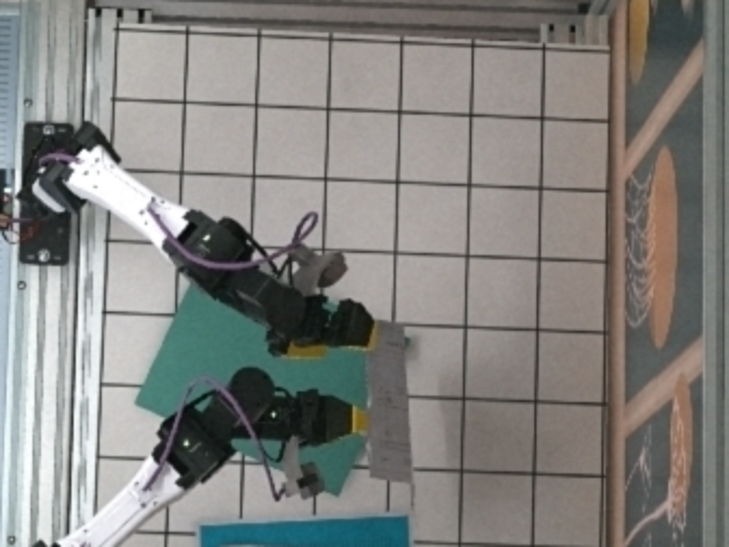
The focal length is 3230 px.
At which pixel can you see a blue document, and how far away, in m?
[323, 530], 4.405 m

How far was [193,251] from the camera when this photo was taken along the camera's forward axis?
3916 mm

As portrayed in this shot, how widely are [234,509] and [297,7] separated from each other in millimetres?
726

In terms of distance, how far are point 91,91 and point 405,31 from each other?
0.455m

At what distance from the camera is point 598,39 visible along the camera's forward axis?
179.56 inches

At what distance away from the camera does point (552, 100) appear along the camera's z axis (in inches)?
178.34

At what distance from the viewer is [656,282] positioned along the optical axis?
4.083m

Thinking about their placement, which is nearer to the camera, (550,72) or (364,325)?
(364,325)

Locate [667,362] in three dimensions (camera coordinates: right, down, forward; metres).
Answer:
(0.373, 0.109, 3.974)

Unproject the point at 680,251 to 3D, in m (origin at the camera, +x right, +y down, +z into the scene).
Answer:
(0.381, -0.026, 3.894)

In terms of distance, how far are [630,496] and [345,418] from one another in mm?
449

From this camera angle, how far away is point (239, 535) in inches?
173.11

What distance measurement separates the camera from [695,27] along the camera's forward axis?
382.6 centimetres

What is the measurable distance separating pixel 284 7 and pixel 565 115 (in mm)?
429

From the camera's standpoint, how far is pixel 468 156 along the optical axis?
4.509 meters

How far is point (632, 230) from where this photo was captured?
431.3 cm

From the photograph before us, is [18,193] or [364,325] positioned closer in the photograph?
[364,325]
